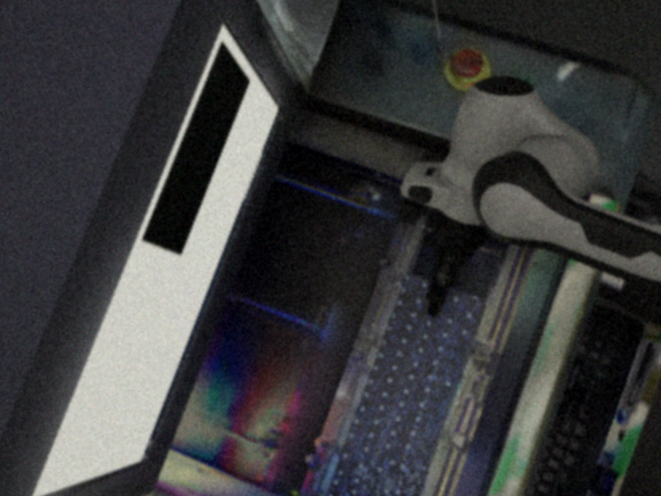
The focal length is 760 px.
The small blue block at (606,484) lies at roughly 43.9 in from the camera.
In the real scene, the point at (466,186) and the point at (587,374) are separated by 16.9 in, point to point.
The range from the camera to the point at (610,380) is 45.6 in.
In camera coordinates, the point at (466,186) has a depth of 36.2 in.
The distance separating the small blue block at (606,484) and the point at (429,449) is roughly 11.1 in.
